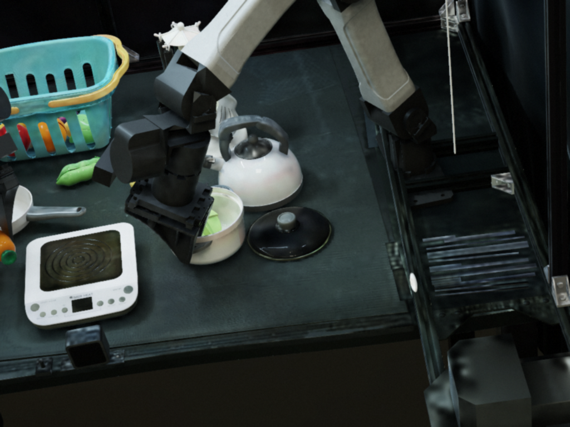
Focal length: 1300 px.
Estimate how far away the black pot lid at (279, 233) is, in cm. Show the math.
Real size ≈ 12.0 cm
Opposite edges: (246, 233), (331, 233)
Apparent size = 331 − 246 = 85 px
Depth = focal length × real size / apparent size = 1300 × 12.0 / 85 = 183.5 cm
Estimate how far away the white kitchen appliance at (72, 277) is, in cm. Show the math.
Real size ≈ 15.3 cm
Opposite edges: (25, 287), (136, 266)
Apparent size = √((136 − 25)² + (287 − 266)²) = 113 px
Depth = focal length × real size / apparent size = 1300 × 15.3 / 113 = 176.0 cm
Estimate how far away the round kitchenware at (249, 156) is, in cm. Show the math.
Real size ≈ 15.2 cm
Opposite edges: (219, 125), (292, 200)
Apparent size = √((292 − 219)² + (200 − 125)²) = 105 px
Depth = focal length × real size / apparent size = 1300 × 15.2 / 105 = 188.2 cm
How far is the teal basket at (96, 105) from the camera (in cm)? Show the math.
Real size ≈ 19.0 cm
Opposite edges: (57, 39), (69, 153)
Apparent size = √((69 − 57)² + (153 − 39)²) = 115 px
Depth = focal length × real size / apparent size = 1300 × 19.0 / 115 = 214.8 cm
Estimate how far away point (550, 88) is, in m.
1.46
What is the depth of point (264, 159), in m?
1.87
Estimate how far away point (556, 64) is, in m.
1.45
